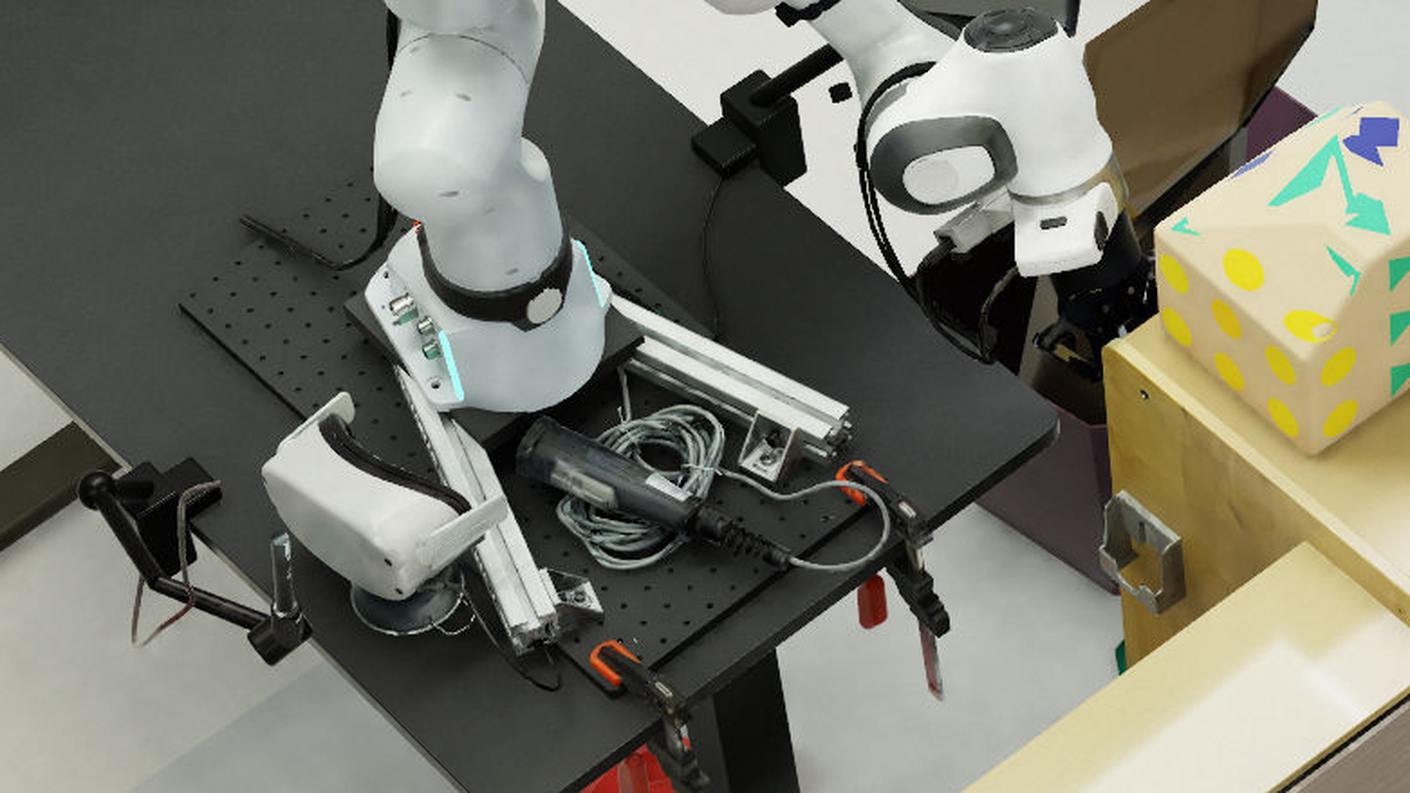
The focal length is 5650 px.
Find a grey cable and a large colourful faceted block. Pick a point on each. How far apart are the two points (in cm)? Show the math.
Grey cable: at (658, 421), depth: about 471.2 cm
Large colourful faceted block: at (1320, 217), depth: about 416.7 cm
Offset in the image plane: about 48.8 cm
Depth offset = 471.2 - 416.7 = 54.5 cm
Total distance = sqrt(offset in the image plane^2 + depth offset^2) = sqrt(48.8^2 + 54.5^2) = 73.2 cm
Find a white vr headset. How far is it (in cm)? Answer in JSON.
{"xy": [324, 508], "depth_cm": 456.0}
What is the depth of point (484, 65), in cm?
443.3
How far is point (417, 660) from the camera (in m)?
4.65
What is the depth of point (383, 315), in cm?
478.6
